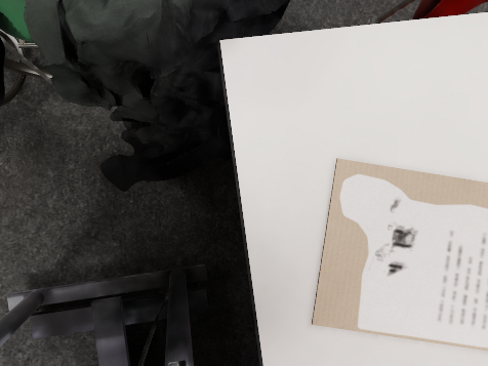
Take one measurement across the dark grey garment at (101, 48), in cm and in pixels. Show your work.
Physical size ≈ 19.1 cm
Edges: (43, 66), (188, 24)
Size in pixels = √((188 - 43)² + (66 - 24)²) = 151 px
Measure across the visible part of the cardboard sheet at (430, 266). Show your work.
Physical size ≈ 21.6 cm
Edges: (419, 340), (444, 175)
Size in pixels = √((444 - 419)² + (340 - 175)²) = 167 px
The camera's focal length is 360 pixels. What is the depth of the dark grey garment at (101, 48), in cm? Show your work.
Distance from the camera = focal length · physical size / size in pixels = 360 · 19.1 / 151 = 45.5 cm
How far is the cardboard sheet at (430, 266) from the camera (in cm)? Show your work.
Distance from the camera = focal length · physical size / size in pixels = 360 · 21.6 / 167 = 46.6 cm
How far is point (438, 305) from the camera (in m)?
0.470
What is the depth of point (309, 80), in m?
0.475
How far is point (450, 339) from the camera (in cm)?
46.9
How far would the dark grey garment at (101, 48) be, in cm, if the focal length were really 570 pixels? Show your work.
Distance from the camera = focal length · physical size / size in pixels = 570 · 19.1 / 151 = 72.1 cm
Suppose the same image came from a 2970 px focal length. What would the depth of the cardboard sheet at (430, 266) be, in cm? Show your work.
Distance from the camera = focal length · physical size / size in pixels = 2970 · 21.6 / 167 = 384.1 cm
